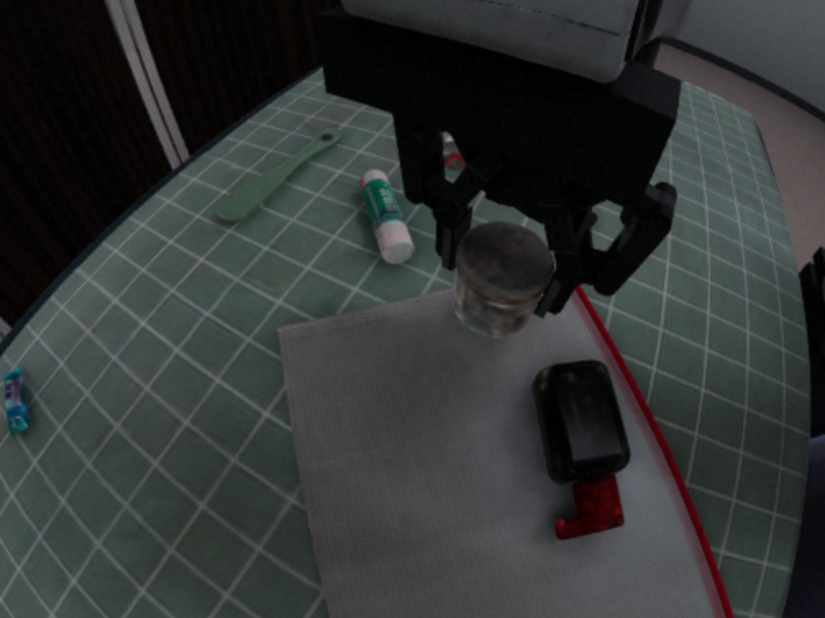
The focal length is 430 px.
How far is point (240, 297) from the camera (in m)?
0.329
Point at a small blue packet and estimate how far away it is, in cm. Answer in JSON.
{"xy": [15, 400], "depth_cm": 24.6}
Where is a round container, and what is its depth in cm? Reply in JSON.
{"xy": [469, 305], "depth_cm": 24.4}
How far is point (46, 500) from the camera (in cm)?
21.5
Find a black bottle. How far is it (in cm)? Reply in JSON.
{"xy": [576, 418], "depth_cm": 22.8}
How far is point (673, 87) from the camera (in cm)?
7.5
